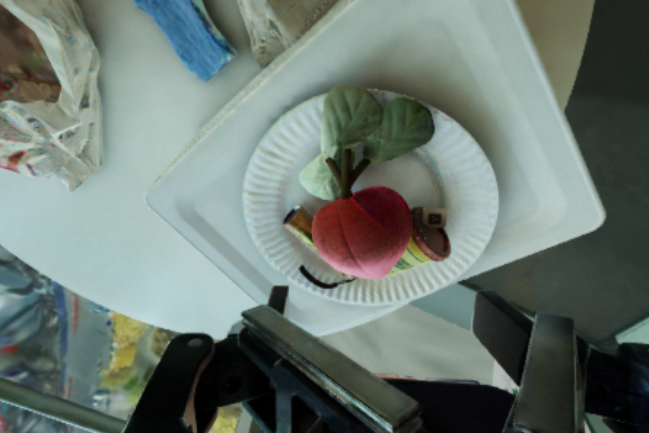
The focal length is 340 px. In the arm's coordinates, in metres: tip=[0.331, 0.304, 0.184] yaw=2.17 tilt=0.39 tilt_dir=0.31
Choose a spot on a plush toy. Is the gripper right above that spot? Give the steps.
Plush toy: pixel (374, 233)
Where the gripper would land: (373, 202)
Error right in the picture ≈ 0.001 m
Error up in the picture ≈ -0.016 m
Picture right, in the arm's axes = (cos(yaw), sin(yaw)) = (cos(2.17), sin(2.17)) = (-0.564, 0.826)
Picture up, in the arm's axes = (-sin(yaw), cos(yaw)) = (-0.826, -0.564)
Move = error right · picture right + error up · picture up = 0.001 · (-0.564, 0.826) + (-0.016) · (-0.826, -0.564) = (0.013, 0.010) m
New position = tip + move = (0.331, 0.304) + (0.013, 0.010) = (0.344, 0.314) m
Length of the move = √(0.013² + 0.010²) = 0.016 m
Lined up (within 0.02 m)? 0.016 < 0.02, so yes
